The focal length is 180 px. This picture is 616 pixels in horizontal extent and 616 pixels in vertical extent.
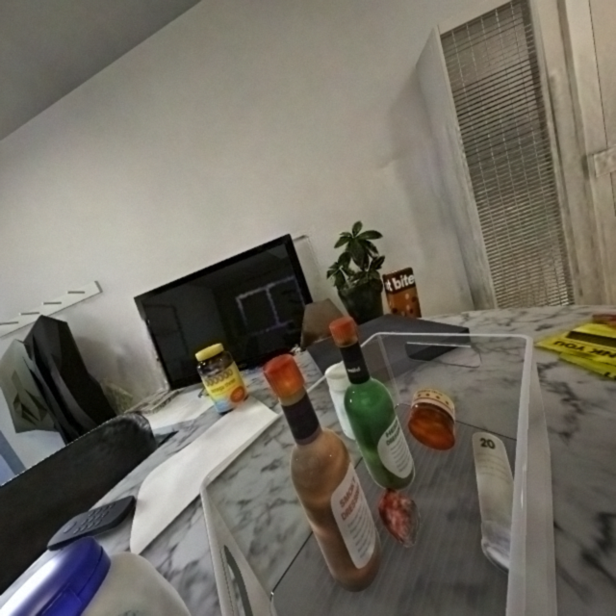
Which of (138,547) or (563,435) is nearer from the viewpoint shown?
(563,435)

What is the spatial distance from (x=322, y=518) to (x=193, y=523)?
22.2cm

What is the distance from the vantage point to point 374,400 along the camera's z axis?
17.4 cm

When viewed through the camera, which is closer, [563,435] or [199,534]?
[563,435]

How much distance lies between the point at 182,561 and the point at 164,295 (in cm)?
111.4

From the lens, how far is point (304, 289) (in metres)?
0.90

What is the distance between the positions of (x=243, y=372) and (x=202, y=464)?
2.422 feet

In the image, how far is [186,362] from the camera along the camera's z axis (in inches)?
41.15

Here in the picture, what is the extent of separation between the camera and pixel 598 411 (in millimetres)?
195

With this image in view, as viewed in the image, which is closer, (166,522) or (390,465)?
(390,465)

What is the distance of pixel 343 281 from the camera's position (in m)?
0.82

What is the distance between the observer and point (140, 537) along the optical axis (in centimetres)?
23.1

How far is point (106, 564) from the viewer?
10.6cm

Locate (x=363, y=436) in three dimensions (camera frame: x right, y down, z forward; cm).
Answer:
(5.4, 12.5, 18.0)

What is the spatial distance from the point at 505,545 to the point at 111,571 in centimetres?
24.1

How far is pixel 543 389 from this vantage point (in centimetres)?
23.7

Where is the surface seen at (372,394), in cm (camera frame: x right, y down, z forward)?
(6.2, 8.3, 17.7)
